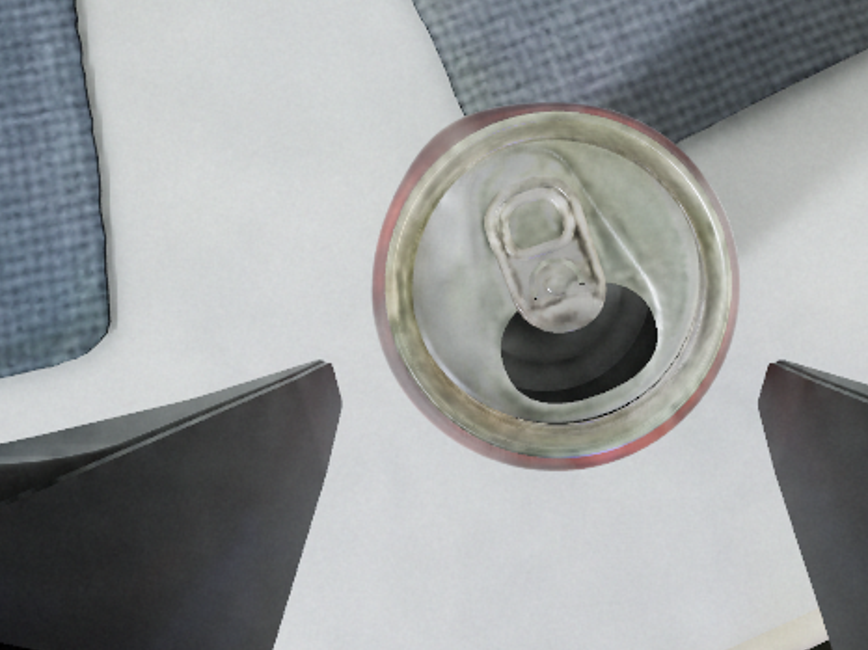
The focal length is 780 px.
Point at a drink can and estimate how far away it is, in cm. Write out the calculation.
Position in the image: (492, 323)
Opposite edges: (371, 286), (740, 286)
Size in pixels = 740 - 371 = 369 px
Real size ≈ 6.0 cm
Depth = focal length × real size / size in pixels = 780 × 6.0 / 369 = 12.7 cm
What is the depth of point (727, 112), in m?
0.24
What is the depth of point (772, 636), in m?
0.24
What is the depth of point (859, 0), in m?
0.25
